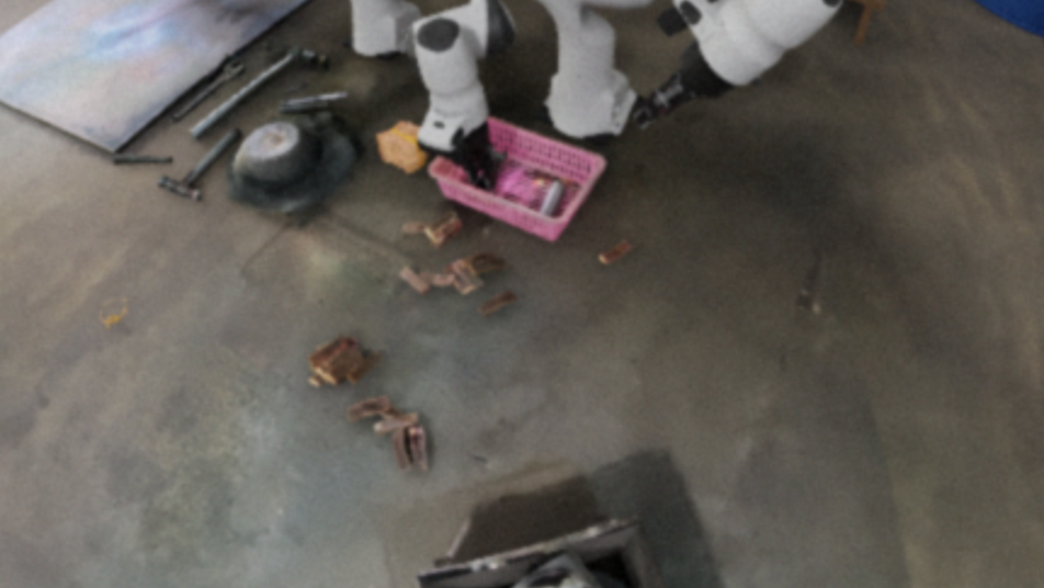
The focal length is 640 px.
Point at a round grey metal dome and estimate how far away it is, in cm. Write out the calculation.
Position in the image: (287, 151)
Endpoints: (235, 177), (318, 136)
Size in the image = √((318 - 235)² + (177 - 136)²) = 93 px
True size ≈ 19.6 cm
Depth = focal length · true size / size in the image = 640 · 19.6 / 93 = 134.9 cm
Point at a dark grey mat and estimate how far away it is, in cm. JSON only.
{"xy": [341, 137], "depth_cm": 133.9}
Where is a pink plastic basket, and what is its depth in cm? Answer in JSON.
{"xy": [496, 200], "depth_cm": 111.3}
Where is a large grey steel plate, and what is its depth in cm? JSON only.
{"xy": [185, 10], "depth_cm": 190.1}
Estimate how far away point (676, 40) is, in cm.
155.6
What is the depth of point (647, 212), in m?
1.156
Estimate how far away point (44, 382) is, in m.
1.001
